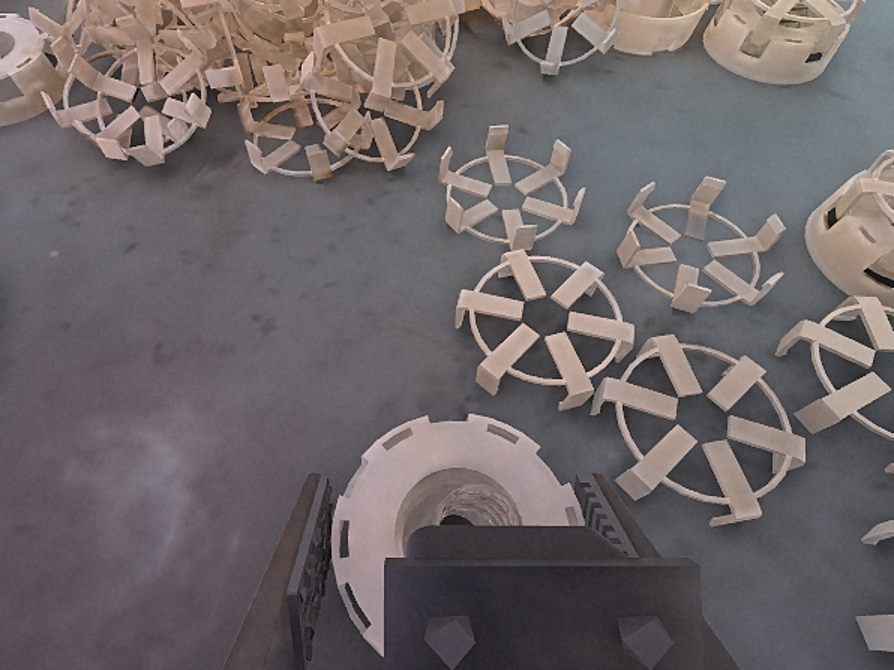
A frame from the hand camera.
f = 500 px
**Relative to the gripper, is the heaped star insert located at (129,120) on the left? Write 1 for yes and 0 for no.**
1

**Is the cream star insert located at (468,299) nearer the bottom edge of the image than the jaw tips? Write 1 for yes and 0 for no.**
0

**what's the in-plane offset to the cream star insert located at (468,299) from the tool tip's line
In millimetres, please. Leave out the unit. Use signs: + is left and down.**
-9, -41

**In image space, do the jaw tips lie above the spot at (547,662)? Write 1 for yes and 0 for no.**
1

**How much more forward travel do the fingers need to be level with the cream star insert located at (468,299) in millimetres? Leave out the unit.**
67

